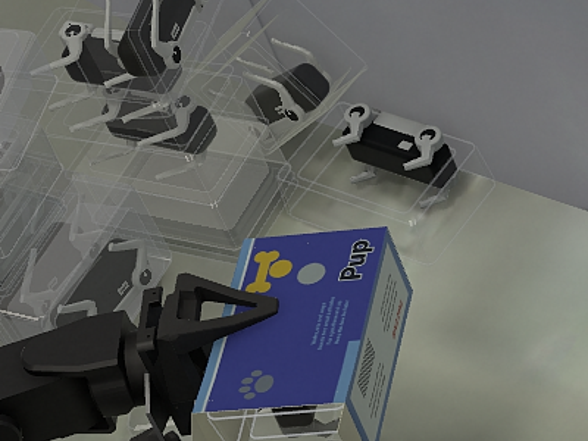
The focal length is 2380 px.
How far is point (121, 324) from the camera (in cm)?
177.0
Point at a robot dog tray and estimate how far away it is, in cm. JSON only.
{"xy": [454, 169], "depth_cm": 205.5}
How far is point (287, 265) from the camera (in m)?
1.777
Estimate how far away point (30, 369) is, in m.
1.762
